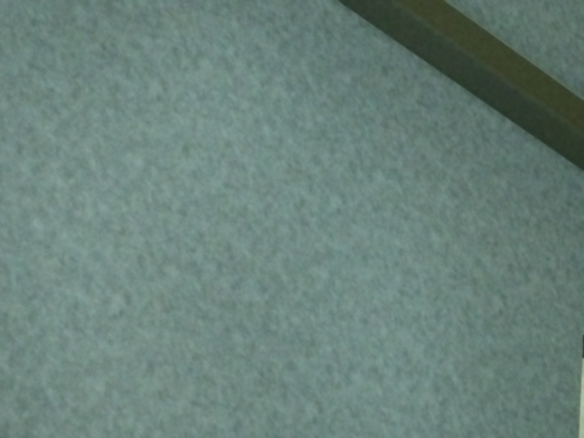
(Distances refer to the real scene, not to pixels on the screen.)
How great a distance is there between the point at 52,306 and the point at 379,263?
197mm

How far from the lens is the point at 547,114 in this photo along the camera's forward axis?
1146 mm

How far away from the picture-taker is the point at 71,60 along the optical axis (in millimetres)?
962

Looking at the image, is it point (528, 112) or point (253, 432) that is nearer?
point (253, 432)

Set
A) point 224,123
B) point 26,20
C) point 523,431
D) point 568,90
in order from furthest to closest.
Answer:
point 568,90 → point 523,431 → point 224,123 → point 26,20

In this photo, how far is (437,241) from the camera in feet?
3.57

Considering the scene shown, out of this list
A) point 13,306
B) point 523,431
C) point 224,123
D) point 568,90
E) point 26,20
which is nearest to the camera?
point 13,306

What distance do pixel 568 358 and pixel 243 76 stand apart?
22.3 cm

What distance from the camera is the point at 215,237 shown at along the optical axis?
0.98 meters

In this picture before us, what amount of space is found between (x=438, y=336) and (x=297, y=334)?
92 mm

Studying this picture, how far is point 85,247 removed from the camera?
0.93 meters

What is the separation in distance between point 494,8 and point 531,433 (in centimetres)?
22.9

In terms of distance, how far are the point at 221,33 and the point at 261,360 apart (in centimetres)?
15.2

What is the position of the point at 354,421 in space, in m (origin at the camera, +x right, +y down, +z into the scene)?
(0.027, 0.086, 1.006)

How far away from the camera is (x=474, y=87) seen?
113.5cm

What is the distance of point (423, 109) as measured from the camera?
3.665 ft

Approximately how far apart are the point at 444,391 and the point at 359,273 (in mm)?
67

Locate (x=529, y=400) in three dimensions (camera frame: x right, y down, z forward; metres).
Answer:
(0.111, 0.084, 1.096)

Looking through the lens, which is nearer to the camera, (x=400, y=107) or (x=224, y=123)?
(x=224, y=123)

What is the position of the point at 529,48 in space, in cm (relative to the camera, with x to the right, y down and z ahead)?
(12.1, -8.7, 119.7)

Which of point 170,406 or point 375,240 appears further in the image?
point 375,240

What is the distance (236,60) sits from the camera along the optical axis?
1.03m

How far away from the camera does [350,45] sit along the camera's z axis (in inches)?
43.11
